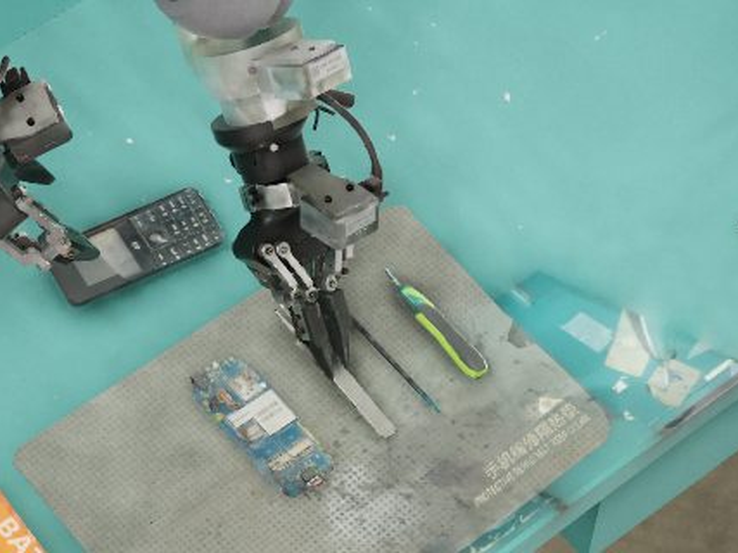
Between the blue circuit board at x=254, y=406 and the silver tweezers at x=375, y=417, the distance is 9 cm.
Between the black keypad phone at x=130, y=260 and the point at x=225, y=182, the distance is 11 cm.
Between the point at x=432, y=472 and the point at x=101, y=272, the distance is 28 cm.
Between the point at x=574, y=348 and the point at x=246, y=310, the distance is 24 cm.
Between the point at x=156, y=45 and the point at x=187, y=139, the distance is 9 cm.
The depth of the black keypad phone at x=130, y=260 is 215 cm.
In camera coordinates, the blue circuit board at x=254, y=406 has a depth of 210 cm.
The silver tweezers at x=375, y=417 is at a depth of 209 cm.
